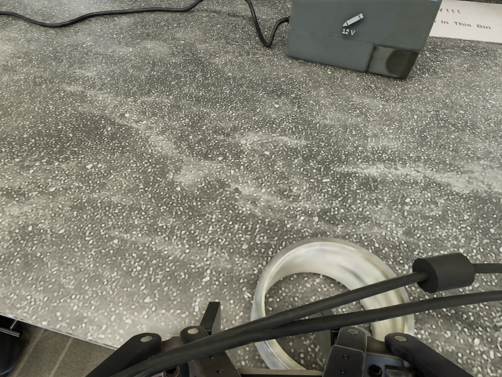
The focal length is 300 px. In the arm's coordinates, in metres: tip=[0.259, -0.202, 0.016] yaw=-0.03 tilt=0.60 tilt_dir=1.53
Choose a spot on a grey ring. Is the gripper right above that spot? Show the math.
Grey ring: at (328, 260)
Going straight down, the gripper lands at: (264, 326)
Offset right in the image ≈ 0.044 m
Offset up in the image ≈ 0.037 m
Image right, in the arm's axes = (cos(yaw), sin(yaw)) = (cos(-0.03), sin(-0.03)) = (1.000, -0.030)
Image up, in the arm's axes = (-sin(yaw), cos(yaw)) = (0.030, 1.000)
Move = offset right * image right + offset up * image up = 0.044 * (1.000, -0.030) + 0.037 * (0.030, 1.000) = (0.045, 0.036) m
Goal = tip + move = (0.259, -0.202) + (0.045, 0.036) = (0.304, -0.166) m
Distance to move = sqrt(0.045^2 + 0.036^2) = 0.058 m
Lined up (within 0.02 m)? 0.058 >= 0.02, so no
